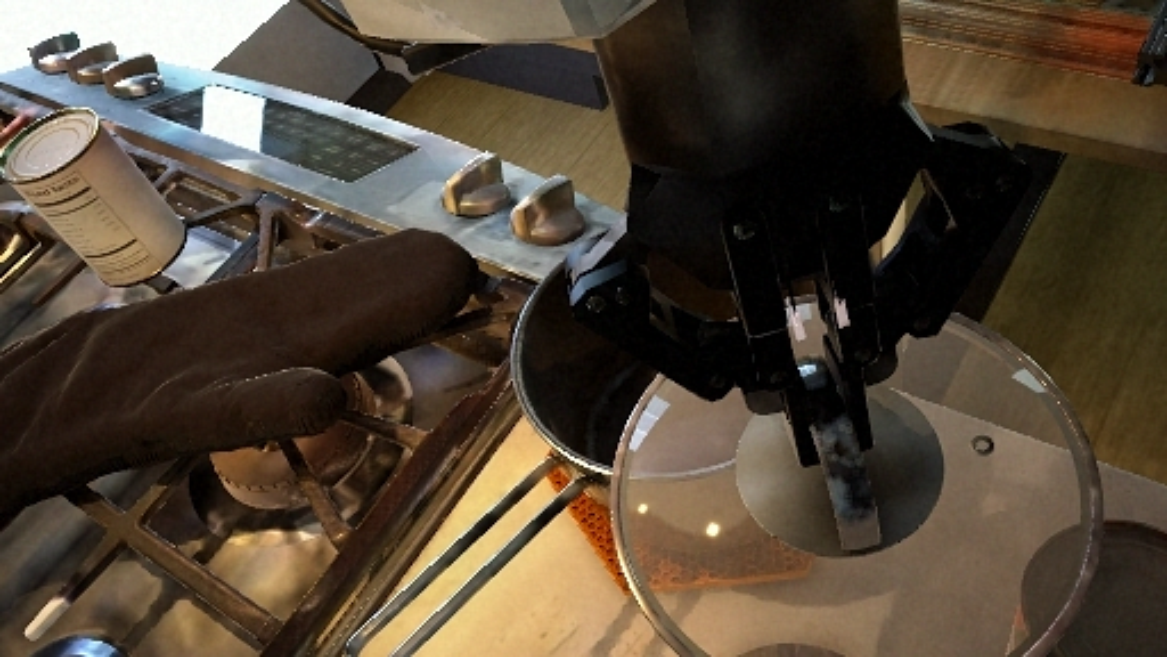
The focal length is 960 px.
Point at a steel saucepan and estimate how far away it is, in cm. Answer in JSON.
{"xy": [577, 379], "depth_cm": 57.8}
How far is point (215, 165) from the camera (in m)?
0.821
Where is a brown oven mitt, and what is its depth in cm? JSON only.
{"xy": [69, 402], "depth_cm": 59.7}
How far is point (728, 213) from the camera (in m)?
0.255
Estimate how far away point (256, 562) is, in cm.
62.8
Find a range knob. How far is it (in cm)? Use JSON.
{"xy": [87, 69], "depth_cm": 97.0}
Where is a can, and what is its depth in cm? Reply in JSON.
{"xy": [128, 213], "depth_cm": 68.8}
